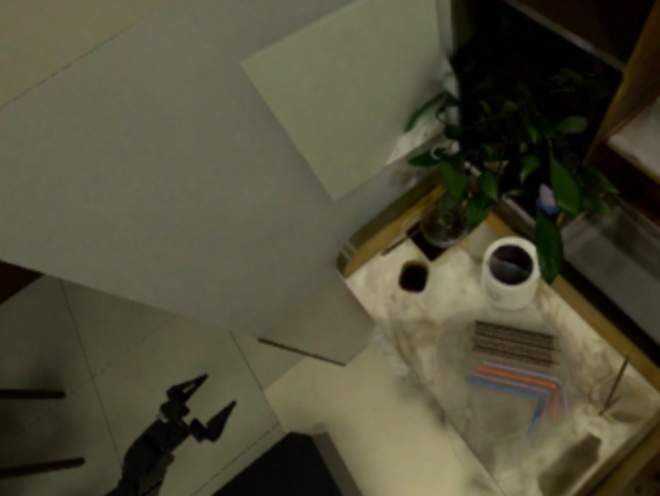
Question: Estimate the distance between the camera and the green leafy plant at (515,132). Give it in inches. Format: JSON
Answer: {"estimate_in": 24}

Question: Depth check: is the white cylindrical container at (517,254) in front of the spot at (544,157) from the camera's point of view? Format: JSON
Answer: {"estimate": false}

Question: Quick one: depth of the spot at (542,243) in inches? Format: JSON
Answer: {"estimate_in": 24}

Question: Looking at this photo, is the spot at (173,349) or the spot at (585,8) farther from where the picture was taken? Format: JSON
Answer: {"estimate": "spot at (173,349)"}

Question: how far away is the spot at (500,144) from the camera in this shot
Give it in inches. Format: JSON
Answer: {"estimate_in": 25}

